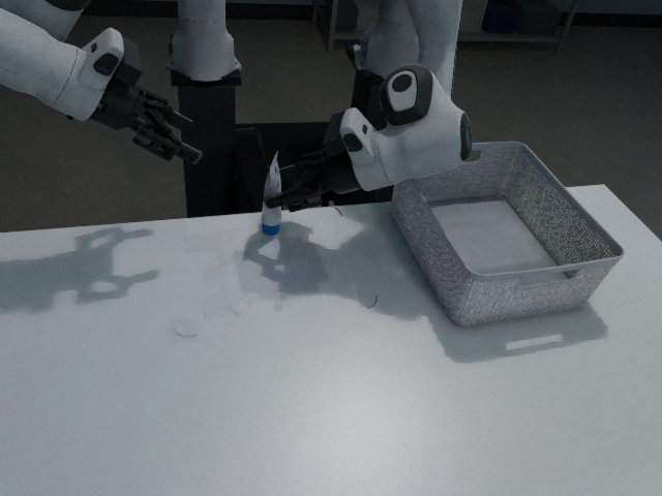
**the gray basket seen at (494,248) further than 0.7 m from cam**
yes

**How far does the spot at pixel (650,296) lie from the point of view of this shot, in m?**
1.017

**Estimate depth: the spot at pixel (313,372). I need it in m.**
0.816

**Report the depth value at the spot at pixel (433,312). I need it in m.**
0.930

**Compute the depth of the spot at pixel (245,138) in camera coordinates. I need it in m.**
1.589

**dist the gray basket seen at (494,248) to the spot at pixel (245,138), in m?**
0.816

**does the spot at pixel (284,177) sit closer to the lens than the spot at pixel (387,342) does**
no

**Based on this photo, what's the distance between the spot at pixel (387,342) and the spot at pixel (313,372), in m?**
0.128

